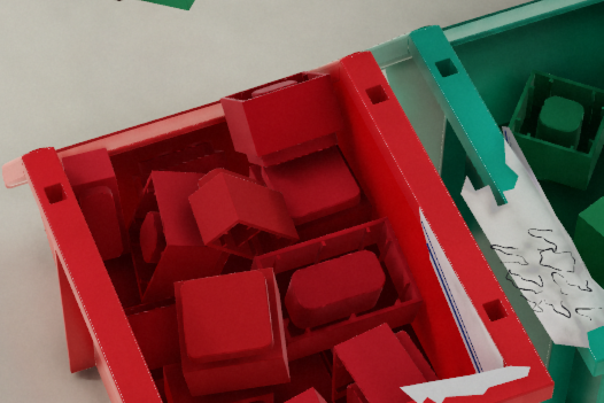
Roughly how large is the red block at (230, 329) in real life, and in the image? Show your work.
Physical size ≈ 3.6 cm
Opposite edges: (222, 274), (239, 389)
Size in pixels = √((239 − 222)² + (389 − 274)²) = 116 px
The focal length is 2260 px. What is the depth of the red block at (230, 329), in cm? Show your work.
Depth = focal length × physical size ÷ size in pixels = 2260 × 3.6 ÷ 116 = 70.1 cm
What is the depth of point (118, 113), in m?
0.822
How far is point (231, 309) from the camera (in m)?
0.686
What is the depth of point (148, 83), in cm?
83.1
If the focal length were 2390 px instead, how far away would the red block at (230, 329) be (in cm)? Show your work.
Depth = focal length × physical size ÷ size in pixels = 2390 × 3.6 ÷ 116 = 74.2 cm
